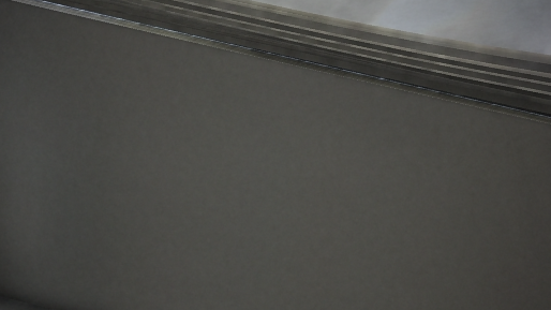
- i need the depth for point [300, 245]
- 53.2 cm
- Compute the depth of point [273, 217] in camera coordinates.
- 52.6 cm
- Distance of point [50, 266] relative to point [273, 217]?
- 6.6 cm
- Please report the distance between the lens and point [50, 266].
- 56.1 cm
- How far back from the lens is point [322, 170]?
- 51.0 cm
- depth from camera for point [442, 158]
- 49.7 cm
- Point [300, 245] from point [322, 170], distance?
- 2.8 cm
